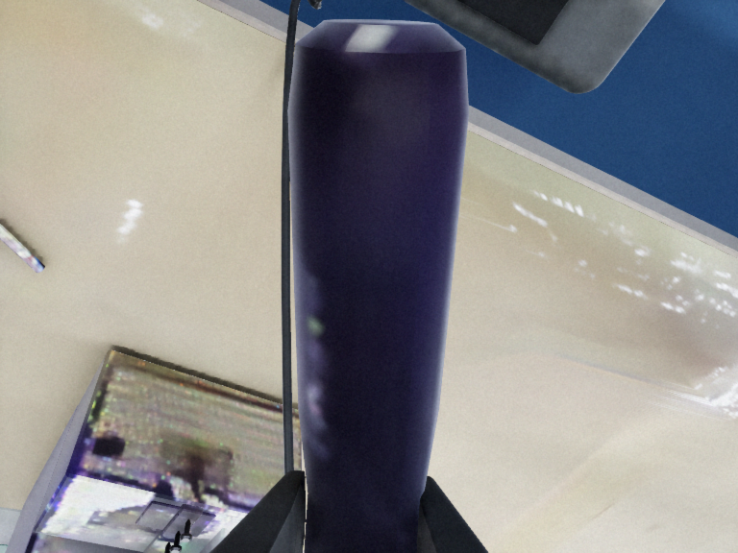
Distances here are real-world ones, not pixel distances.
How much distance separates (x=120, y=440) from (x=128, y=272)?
0.080m

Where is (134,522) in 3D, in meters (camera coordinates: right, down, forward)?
(-0.112, 0.118, 0.277)

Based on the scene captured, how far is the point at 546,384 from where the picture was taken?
1.199ft

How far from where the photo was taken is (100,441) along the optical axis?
0.267 meters

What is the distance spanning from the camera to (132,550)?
29.3 centimetres

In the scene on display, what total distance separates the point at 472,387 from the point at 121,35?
266 mm

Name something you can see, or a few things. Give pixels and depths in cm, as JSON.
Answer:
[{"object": "dark purple screwdriver", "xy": [358, 108], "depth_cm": 6.1}]

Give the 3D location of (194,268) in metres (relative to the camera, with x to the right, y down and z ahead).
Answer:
(-0.085, -0.004, 0.281)

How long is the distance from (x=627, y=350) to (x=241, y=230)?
24.0 centimetres

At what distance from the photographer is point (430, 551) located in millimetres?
82

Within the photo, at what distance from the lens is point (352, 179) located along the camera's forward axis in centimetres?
6.5

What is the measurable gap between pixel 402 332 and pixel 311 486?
35 millimetres

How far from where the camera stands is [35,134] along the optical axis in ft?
0.760

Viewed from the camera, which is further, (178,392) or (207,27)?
(178,392)

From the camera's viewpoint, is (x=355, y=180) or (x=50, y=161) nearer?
(x=355, y=180)

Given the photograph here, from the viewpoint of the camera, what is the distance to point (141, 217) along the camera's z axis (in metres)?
0.261

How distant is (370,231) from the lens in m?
0.067

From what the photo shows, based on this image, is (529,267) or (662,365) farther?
(662,365)
